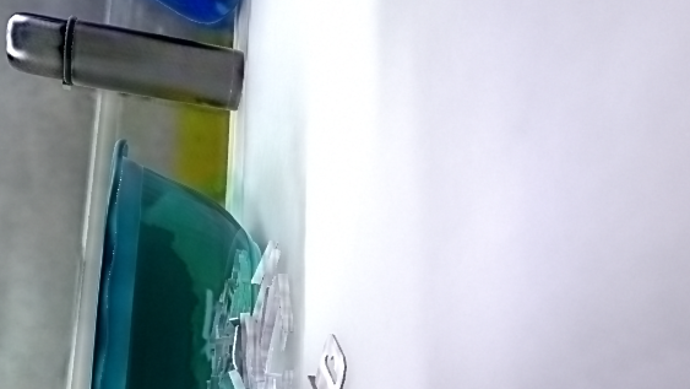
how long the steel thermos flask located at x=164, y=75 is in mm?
180
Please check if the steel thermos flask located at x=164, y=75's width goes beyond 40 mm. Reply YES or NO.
YES
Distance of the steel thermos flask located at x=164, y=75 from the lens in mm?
767
